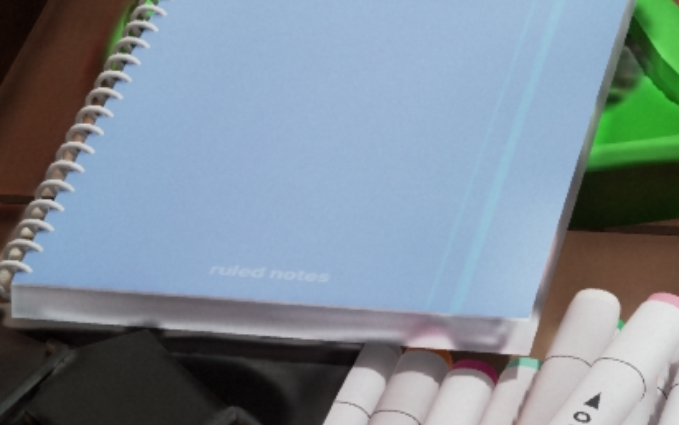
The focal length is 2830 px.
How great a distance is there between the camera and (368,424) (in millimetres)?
804

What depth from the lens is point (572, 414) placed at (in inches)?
29.49

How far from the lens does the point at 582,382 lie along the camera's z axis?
0.76 metres

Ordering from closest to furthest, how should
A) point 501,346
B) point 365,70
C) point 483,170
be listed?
point 501,346
point 483,170
point 365,70

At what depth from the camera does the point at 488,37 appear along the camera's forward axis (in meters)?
0.94

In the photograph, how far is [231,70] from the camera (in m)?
0.94

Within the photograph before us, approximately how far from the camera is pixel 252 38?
0.96 meters

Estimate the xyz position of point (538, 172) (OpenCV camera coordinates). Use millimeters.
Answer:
(61, -12, 871)

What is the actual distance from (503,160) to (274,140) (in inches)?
2.96

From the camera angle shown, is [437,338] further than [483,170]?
No

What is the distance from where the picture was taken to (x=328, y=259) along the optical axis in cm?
84.2

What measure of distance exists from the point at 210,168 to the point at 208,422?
0.12 metres

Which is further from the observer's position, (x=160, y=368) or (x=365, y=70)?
(x=365, y=70)

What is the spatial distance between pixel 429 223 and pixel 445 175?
0.087 feet

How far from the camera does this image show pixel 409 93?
0.92 m

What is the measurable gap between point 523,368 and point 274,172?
115 mm

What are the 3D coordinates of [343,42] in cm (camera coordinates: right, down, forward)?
(0.1, -5.7, 94.9)
